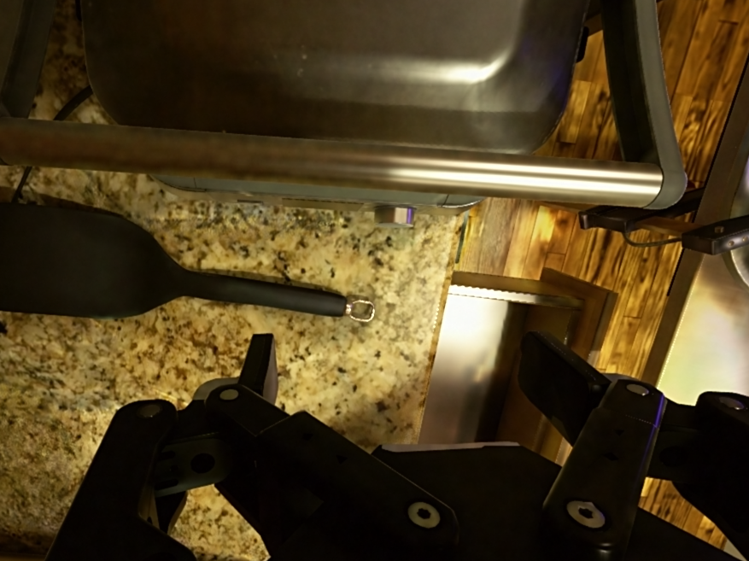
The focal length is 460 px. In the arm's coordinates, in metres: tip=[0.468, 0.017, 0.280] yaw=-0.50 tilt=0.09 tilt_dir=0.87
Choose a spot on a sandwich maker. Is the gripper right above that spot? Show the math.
Sandwich maker: pixel (435, 11)
Spot straight below the gripper: (339, 243)
Offset right in the image ≈ 0.037 m
Offset up in the image ≈ 0.140 m
Image right, in the arm's axes = (cos(yaw), sin(yaw)) = (cos(-0.50), sin(-0.50)) = (0.878, -0.479)
Image up, in the arm's axes = (-sin(yaw), cos(yaw)) = (0.479, 0.878)
Move = offset right × image right + offset up × image up = 0.037 × (0.878, -0.479) + 0.140 × (0.479, 0.878) = (0.100, 0.105) m
Goal = tip + move = (0.468, 0.017) + (0.100, 0.105) = (0.568, 0.122) m
Distance to move = √(0.100² + 0.105²) = 0.145 m
Lined up (within 0.02 m)? 0.145 ≥ 0.02, so no
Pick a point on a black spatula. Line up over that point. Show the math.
Black spatula: pixel (85, 271)
Spot straight below the gripper: (339, 243)
Offset right in the image ≈ -0.224 m
Offset up in the image ≈ -0.018 m
Image right, in the arm's axes = (cos(yaw), sin(yaw)) = (cos(-0.50), sin(-0.50)) = (0.878, -0.479)
Image up, in the arm's axes = (-sin(yaw), cos(yaw)) = (0.479, 0.878)
Move = offset right × image right + offset up × image up = -0.224 × (0.878, -0.479) + (-0.018) × (0.479, 0.878) = (-0.205, 0.091) m
Goal = tip + move = (0.468, 0.017) + (-0.205, 0.091) = (0.263, 0.108) m
Distance to move = √((-0.205)² + 0.091²) = 0.224 m
Lined up already (within 0.02 m)? 0.224 ≥ 0.02, so no
